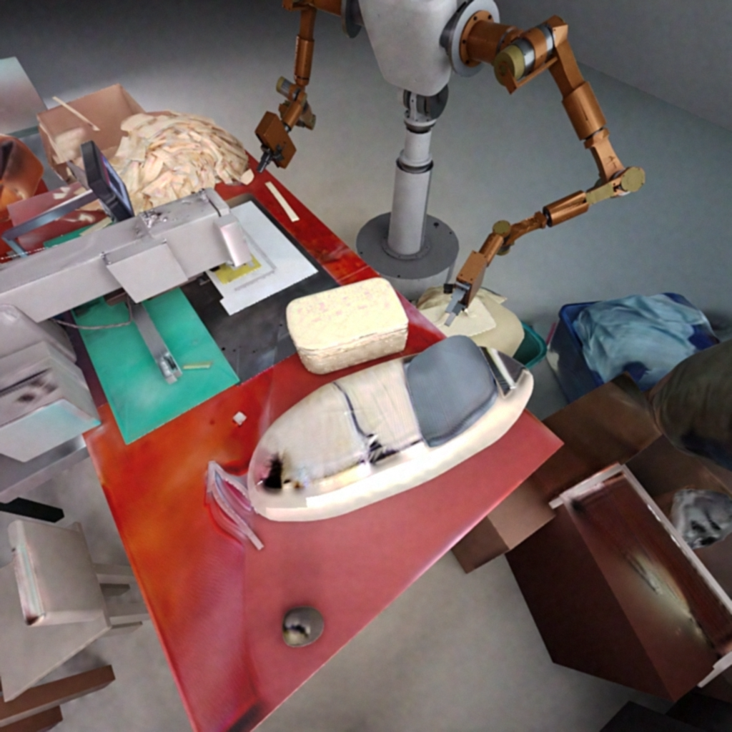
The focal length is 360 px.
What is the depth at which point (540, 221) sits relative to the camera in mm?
977

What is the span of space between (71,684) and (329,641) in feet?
3.302

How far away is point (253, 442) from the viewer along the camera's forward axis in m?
0.853

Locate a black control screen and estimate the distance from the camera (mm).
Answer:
(96, 169), 912 mm

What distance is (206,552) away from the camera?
730 millimetres

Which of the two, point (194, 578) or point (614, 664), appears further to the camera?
point (614, 664)

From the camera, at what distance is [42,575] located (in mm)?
827

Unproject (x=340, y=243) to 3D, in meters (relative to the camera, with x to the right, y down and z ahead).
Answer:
(-0.086, -0.413, 1.224)

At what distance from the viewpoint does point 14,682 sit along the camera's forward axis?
87.5 centimetres

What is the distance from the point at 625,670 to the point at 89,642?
1.326 metres

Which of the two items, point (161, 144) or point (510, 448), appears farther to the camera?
point (161, 144)

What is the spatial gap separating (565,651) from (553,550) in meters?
0.384

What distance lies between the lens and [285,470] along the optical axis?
69.1 cm

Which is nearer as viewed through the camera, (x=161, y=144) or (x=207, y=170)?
(x=161, y=144)

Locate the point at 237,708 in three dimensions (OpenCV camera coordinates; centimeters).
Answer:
(-21.5, 57.3, 60.8)

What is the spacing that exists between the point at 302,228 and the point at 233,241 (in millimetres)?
388

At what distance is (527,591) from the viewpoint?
4.265ft

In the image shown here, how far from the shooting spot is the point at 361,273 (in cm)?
114.9

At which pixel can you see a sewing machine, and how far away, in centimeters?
(174, 234), 87.5 centimeters
